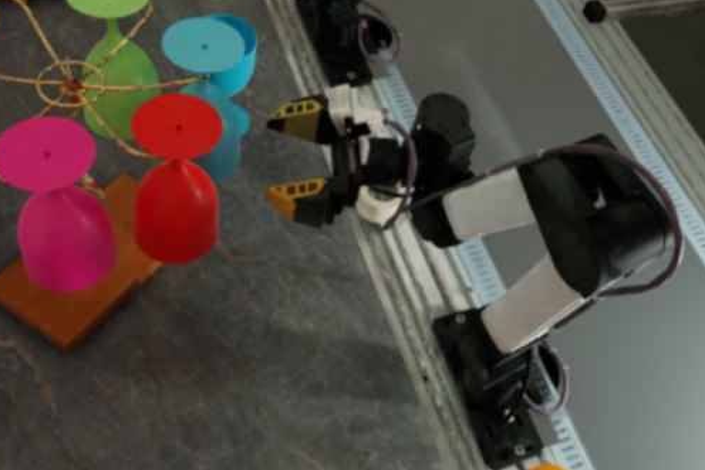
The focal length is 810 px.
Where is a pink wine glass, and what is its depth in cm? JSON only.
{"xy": [70, 237], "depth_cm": 71.1}
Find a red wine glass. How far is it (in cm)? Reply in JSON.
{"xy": [162, 198], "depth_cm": 74.8}
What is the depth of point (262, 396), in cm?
92.7
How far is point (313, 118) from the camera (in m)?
0.925
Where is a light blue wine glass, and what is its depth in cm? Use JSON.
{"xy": [186, 43], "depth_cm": 76.6}
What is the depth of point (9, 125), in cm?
106.0
